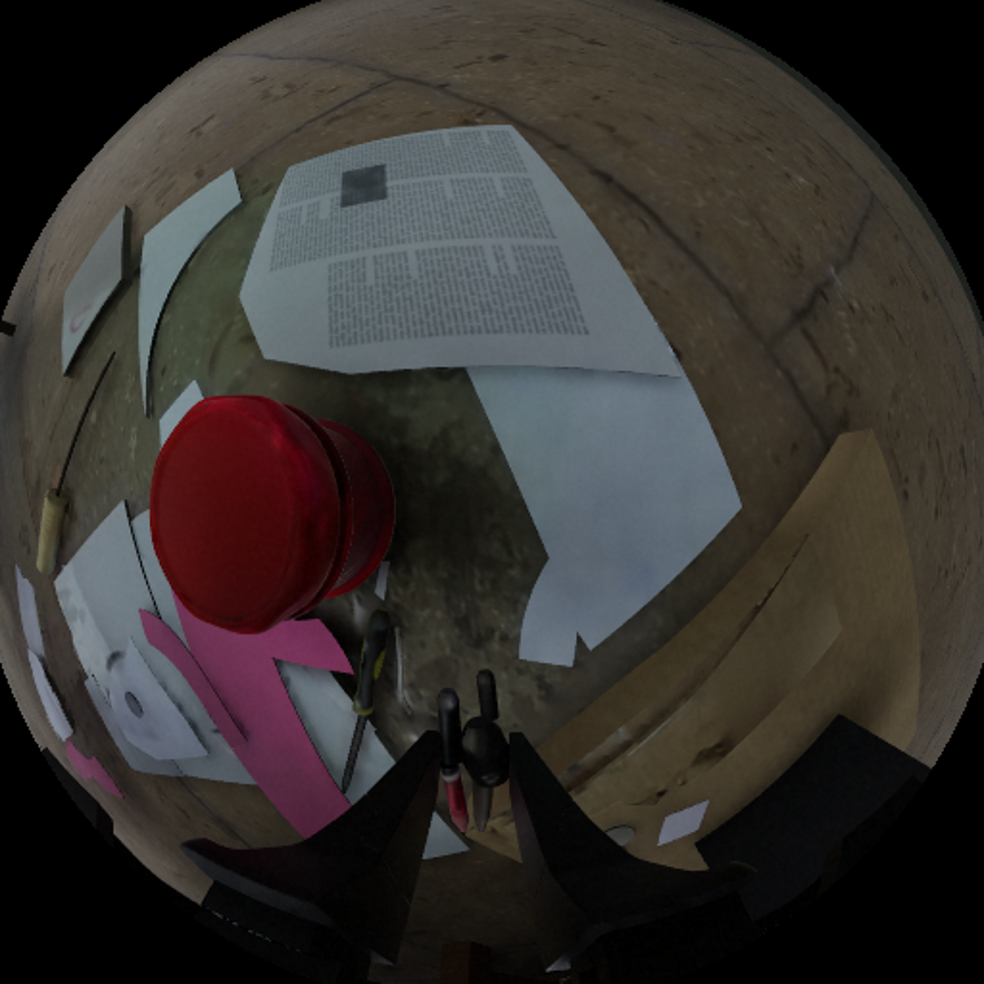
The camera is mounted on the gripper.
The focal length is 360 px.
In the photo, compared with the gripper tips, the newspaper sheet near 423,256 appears higher.
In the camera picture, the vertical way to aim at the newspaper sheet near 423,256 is up.
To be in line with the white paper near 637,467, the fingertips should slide 8.1 centimetres to the right.
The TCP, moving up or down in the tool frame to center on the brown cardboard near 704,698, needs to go 2.5 centimetres down.
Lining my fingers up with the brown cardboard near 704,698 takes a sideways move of 10.8 centimetres to the right.
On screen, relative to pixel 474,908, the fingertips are higher.
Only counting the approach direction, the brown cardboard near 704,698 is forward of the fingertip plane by 3.5 centimetres.
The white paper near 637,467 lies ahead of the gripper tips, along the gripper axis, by 8.9 centimetres.
